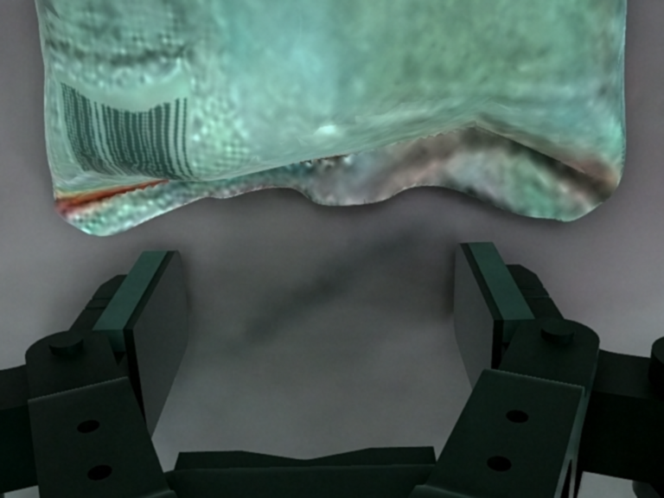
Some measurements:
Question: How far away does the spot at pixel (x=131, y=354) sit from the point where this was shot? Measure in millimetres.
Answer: 123 millimetres

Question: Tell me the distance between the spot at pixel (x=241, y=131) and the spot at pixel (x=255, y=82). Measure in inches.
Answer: 0.3 inches

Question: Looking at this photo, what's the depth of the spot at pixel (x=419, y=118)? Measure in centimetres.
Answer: 12.5 centimetres

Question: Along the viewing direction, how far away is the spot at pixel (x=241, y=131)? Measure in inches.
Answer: 4.5 inches

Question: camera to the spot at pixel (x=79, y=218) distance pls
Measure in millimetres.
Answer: 157 millimetres

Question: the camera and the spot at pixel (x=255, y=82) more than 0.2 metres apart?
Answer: no

